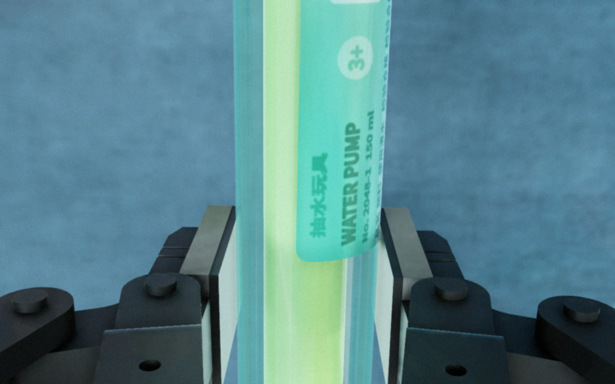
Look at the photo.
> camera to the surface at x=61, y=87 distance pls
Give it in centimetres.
21.7 cm
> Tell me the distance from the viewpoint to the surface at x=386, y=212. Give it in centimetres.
15.2 cm
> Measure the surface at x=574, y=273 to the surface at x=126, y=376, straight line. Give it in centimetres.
18.2 cm
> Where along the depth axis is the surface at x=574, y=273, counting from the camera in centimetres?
23.3 cm
